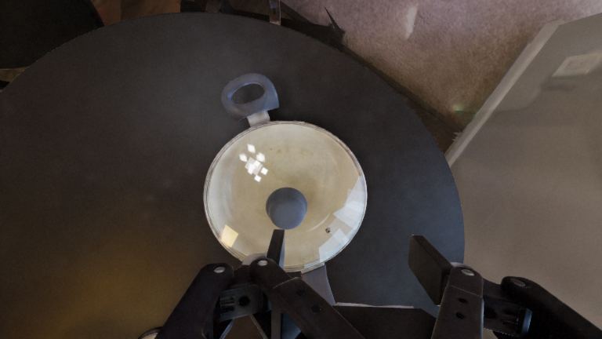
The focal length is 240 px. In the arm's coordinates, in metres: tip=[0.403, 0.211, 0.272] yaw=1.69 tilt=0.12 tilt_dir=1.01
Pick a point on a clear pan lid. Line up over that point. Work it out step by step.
Clear pan lid: at (313, 167)
Where the gripper would land: (310, 163)
Gap right in the picture ≈ 0.005 m
Gap up in the picture ≈ -0.006 m
Picture right, in the arm's axes = (cos(yaw), sin(yaw)) = (cos(1.69), sin(1.69)) = (-0.119, 0.993)
Picture up, in the arm's axes = (-sin(yaw), cos(yaw)) = (-0.993, -0.119)
Move = gap right × picture right + gap up × picture up = 0.005 × (-0.119, 0.993) + (-0.006) × (-0.993, -0.119) = (0.005, 0.006) m
Goal = tip + move = (0.403, 0.211) + (0.005, 0.006) = (0.408, 0.217) m
Length of the move = √(0.005² + 0.006²) = 0.008 m
Already lined up (within 0.02 m)? 0.008 < 0.02, so yes
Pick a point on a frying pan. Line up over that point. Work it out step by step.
Frying pan: at (261, 107)
Where the gripper would land: (310, 163)
Gap right in the picture ≈ -0.075 m
Gap up in the picture ≈ 0.080 m
Picture right, in the arm's axes = (cos(yaw), sin(yaw)) = (cos(1.69), sin(1.69)) = (-0.119, 0.993)
Picture up, in the arm's axes = (-sin(yaw), cos(yaw)) = (-0.993, -0.119)
Move = gap right × picture right + gap up × picture up = -0.075 × (-0.119, 0.993) + 0.080 × (-0.993, -0.119) = (-0.071, -0.084) m
Goal = tip + move = (0.403, 0.211) + (-0.071, -0.084) = (0.332, 0.127) m
Length of the move = √((-0.071)² + (-0.084)²) = 0.110 m
Already lined up (within 0.02 m)? 0.110 ≥ 0.02, so no
